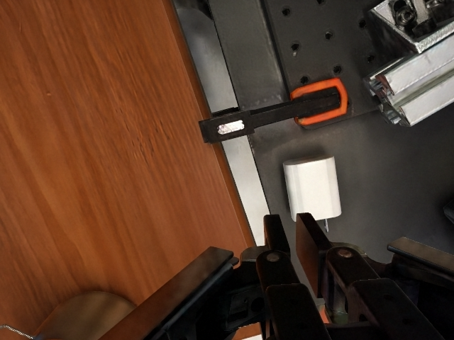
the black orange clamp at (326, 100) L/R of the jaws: right
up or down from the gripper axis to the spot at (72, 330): down
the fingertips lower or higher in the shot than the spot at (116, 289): higher
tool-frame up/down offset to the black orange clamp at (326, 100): up by 54mm
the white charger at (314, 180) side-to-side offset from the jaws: right by 39mm
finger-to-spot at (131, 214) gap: 151mm
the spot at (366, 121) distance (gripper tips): 153mm
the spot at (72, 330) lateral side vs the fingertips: left
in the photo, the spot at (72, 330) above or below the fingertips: below
